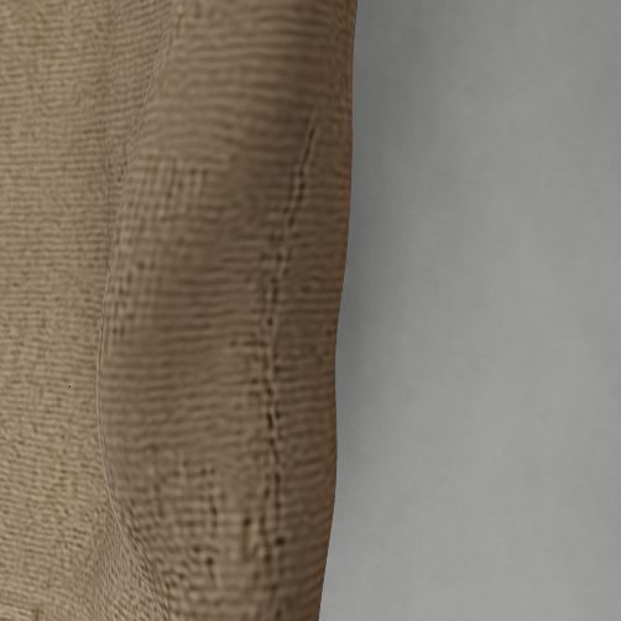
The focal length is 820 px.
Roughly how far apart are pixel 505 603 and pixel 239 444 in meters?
0.090

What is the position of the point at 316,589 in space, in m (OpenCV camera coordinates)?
(0.001, 0.048, 0.143)

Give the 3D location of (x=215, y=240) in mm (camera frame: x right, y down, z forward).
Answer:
(-16, -12, 139)

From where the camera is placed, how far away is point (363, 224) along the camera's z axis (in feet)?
0.673

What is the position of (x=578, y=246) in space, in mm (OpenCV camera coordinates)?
(57, -14, 189)

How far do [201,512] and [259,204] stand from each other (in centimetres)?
5.4

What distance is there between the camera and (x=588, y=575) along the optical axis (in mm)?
191

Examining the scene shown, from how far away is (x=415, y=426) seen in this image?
0.666ft

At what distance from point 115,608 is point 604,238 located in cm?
14.2

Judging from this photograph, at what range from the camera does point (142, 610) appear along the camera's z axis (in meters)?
0.189

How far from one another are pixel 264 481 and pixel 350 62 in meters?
0.075

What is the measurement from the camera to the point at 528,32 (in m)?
0.190

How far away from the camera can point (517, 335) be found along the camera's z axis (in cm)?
19.4

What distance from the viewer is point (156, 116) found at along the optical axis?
141 mm

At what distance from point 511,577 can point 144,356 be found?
0.351 feet

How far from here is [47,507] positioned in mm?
224

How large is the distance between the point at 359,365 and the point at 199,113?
0.293 ft

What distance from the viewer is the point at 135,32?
0.661 feet
